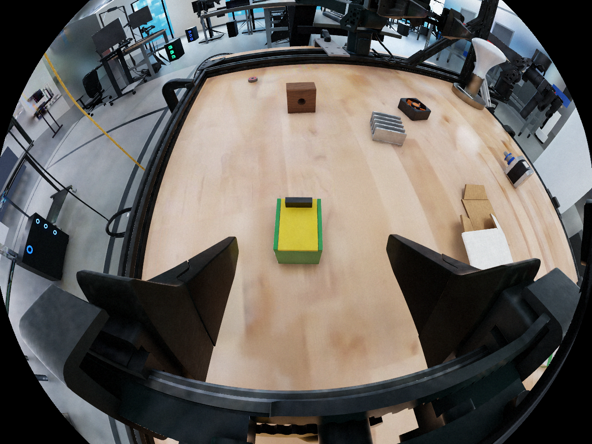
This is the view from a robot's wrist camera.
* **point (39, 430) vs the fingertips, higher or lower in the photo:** lower
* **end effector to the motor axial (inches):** 4.4
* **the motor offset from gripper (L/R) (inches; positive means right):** 14.0
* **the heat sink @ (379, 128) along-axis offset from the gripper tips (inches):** 6.0
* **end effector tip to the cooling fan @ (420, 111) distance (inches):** 11.7
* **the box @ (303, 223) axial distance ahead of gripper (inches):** 1.6
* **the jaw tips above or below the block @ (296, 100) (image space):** below
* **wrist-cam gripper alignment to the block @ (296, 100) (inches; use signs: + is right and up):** (-0.3, 4.1)
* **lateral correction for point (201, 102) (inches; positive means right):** -7.1
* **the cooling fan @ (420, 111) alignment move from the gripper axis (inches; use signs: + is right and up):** (7.4, 4.3)
